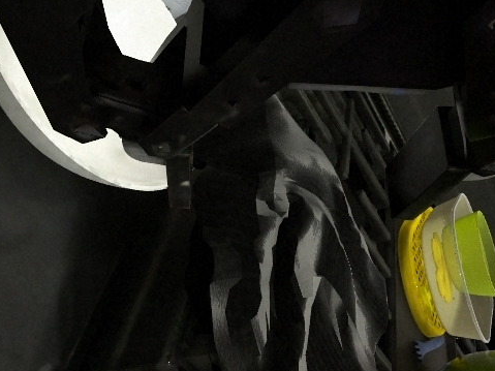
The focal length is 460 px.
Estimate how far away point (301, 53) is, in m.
0.079
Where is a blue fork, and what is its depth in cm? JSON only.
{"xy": [436, 342], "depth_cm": 59.2}
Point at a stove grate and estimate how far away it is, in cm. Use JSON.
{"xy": [374, 225], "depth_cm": 53.8}
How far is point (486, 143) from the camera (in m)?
0.108
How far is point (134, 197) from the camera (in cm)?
37.5
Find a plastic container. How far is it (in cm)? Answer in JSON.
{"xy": [443, 266], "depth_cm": 51.8}
